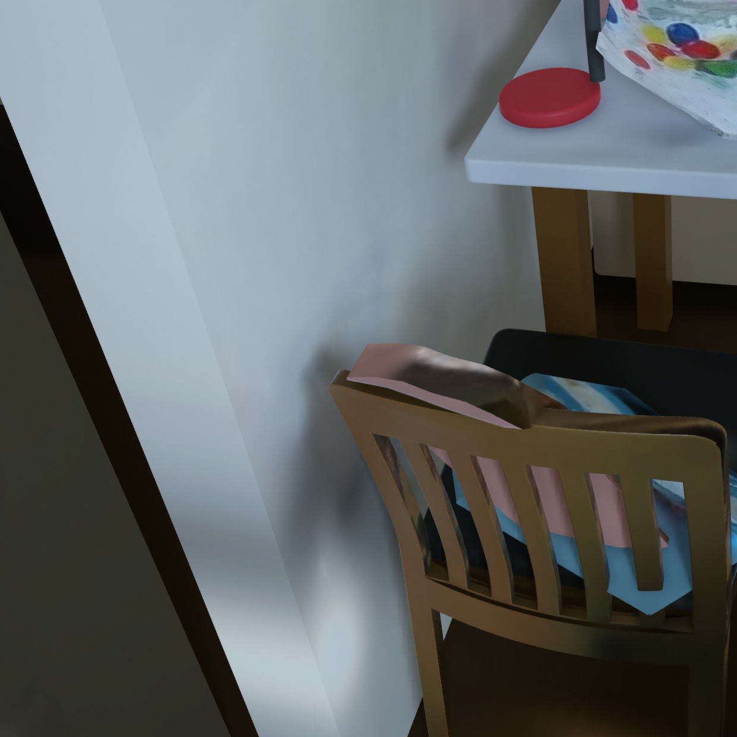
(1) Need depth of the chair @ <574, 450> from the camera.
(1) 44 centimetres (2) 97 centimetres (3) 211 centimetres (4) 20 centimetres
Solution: 2
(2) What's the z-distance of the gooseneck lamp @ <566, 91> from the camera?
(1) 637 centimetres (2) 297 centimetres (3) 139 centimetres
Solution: 3
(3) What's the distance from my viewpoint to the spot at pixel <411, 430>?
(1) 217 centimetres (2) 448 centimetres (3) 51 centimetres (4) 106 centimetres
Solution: 4
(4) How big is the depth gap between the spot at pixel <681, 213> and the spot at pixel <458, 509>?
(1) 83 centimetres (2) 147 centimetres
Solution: 1
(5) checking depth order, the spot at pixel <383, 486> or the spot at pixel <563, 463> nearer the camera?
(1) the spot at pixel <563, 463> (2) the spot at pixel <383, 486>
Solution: 1
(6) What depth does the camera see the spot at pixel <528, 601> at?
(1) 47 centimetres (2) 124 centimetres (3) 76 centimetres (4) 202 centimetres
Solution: 2
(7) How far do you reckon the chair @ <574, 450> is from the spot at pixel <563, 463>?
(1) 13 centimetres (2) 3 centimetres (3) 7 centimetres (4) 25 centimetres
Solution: 2
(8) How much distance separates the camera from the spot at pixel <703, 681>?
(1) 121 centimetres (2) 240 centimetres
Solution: 1
